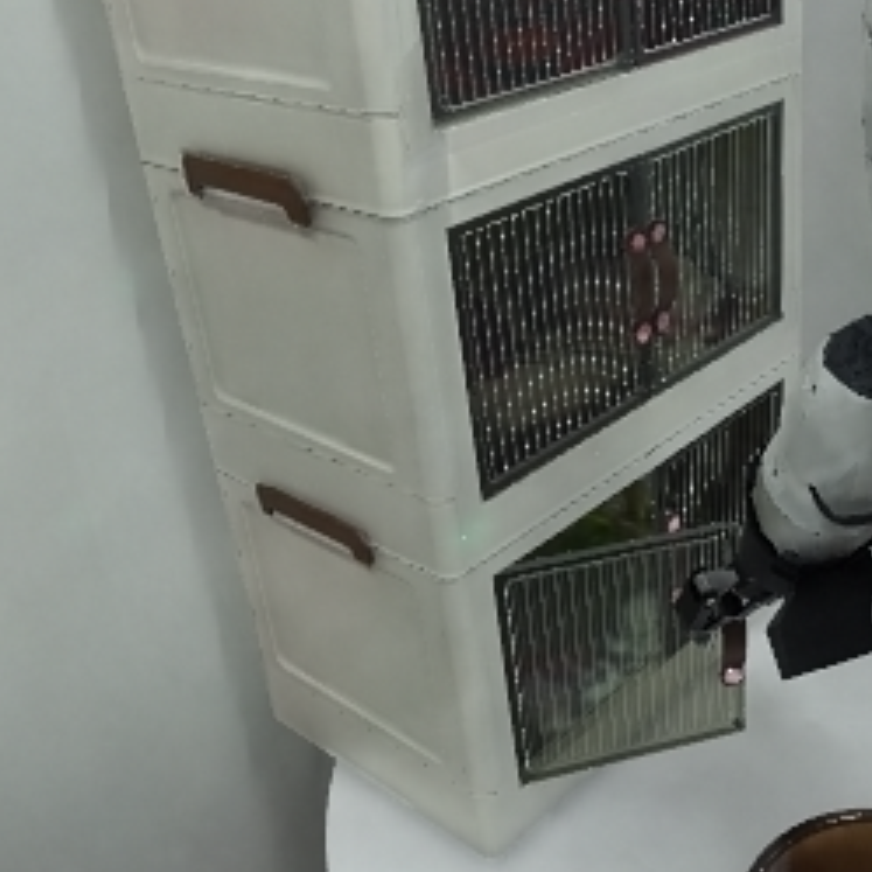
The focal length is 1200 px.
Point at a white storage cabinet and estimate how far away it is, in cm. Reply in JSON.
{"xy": [467, 96], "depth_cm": 74.9}
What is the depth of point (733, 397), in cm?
107.1
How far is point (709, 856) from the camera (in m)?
0.943
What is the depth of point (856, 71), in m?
1.560
